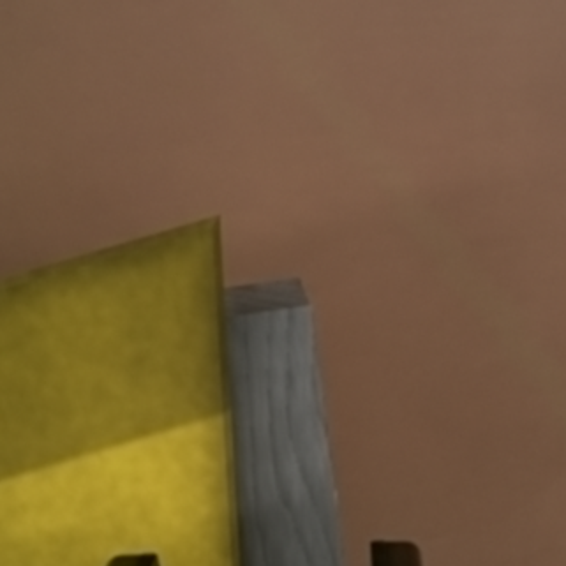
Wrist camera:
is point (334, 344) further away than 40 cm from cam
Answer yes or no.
no
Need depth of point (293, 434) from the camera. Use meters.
roughly 0.191 m
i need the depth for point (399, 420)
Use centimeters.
roughly 28.9 cm
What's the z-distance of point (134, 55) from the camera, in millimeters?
roughly 268 mm
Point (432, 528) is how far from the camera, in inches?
roughly 11.6 in
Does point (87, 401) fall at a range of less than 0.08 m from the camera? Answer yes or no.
no
